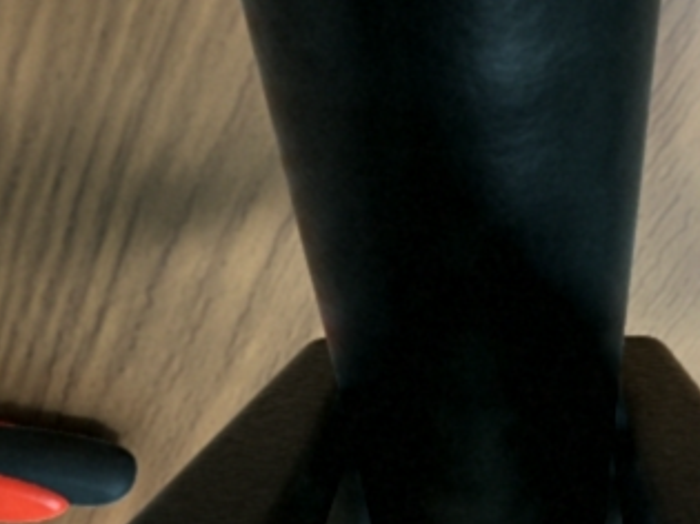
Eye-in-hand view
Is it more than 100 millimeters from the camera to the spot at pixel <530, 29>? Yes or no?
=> No
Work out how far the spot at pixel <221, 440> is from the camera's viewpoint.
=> 71 millimeters
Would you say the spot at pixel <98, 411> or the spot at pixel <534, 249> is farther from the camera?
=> The spot at pixel <98, 411>
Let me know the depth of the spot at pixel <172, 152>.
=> 212 millimeters
